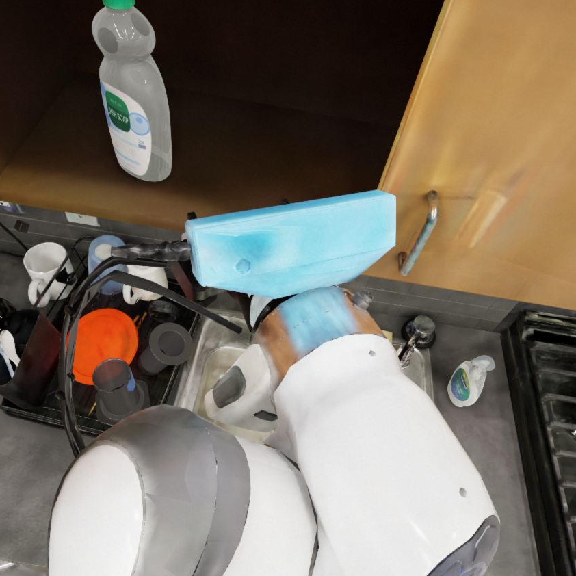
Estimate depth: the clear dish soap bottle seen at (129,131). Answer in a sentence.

From where the picture was taken, the clear dish soap bottle seen at (129,131) is about 54.6 cm away.

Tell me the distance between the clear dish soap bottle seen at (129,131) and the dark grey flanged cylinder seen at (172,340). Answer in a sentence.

Between the clear dish soap bottle seen at (129,131) and the dark grey flanged cylinder seen at (172,340), the distance is 48.1 cm.

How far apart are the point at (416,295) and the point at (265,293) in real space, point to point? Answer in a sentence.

The real-world distance between the point at (416,295) and the point at (265,293) is approximately 85.9 cm.

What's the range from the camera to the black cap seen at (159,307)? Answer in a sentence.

The black cap seen at (159,307) appears at a camera distance of 99.4 cm.

